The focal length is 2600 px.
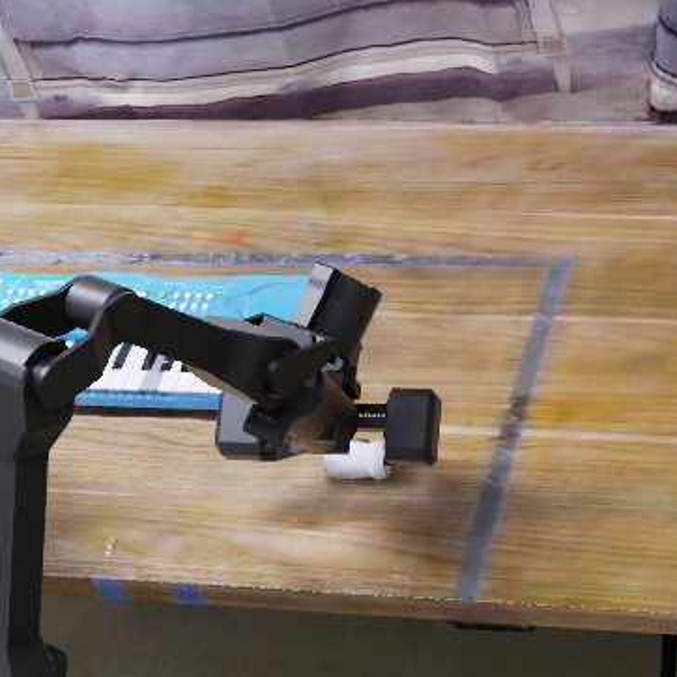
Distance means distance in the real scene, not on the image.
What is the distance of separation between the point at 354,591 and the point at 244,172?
2.277ft

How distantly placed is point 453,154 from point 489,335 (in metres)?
0.331

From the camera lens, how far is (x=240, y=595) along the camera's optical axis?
2169 mm

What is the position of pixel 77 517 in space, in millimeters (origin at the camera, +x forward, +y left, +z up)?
(2270, 227, -155)

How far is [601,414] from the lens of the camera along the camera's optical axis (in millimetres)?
2281

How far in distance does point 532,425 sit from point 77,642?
4.400 ft

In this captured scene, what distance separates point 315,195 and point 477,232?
0.194 m

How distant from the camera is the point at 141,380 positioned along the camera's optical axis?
2366 mm

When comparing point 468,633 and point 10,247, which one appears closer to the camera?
point 10,247

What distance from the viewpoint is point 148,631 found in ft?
11.392

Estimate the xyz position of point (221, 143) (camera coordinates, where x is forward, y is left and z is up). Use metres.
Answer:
(2.763, 0.124, 0.207)

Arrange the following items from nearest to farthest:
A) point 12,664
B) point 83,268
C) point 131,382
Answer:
point 12,664
point 131,382
point 83,268

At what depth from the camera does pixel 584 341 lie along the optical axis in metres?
2.374

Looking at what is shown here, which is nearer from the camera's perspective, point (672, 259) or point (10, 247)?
point (672, 259)

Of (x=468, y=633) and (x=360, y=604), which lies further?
(x=468, y=633)

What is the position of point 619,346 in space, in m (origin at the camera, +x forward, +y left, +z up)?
(2.359, -0.255, -0.008)

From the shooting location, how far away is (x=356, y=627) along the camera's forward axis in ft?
11.211

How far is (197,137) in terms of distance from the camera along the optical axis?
2.780 metres

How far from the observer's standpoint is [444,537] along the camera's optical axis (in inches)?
85.60

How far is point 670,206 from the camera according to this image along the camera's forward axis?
2.536 metres

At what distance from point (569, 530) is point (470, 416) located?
189 millimetres

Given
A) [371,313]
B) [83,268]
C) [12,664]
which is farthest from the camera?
[83,268]

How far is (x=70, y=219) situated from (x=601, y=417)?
26.55 inches
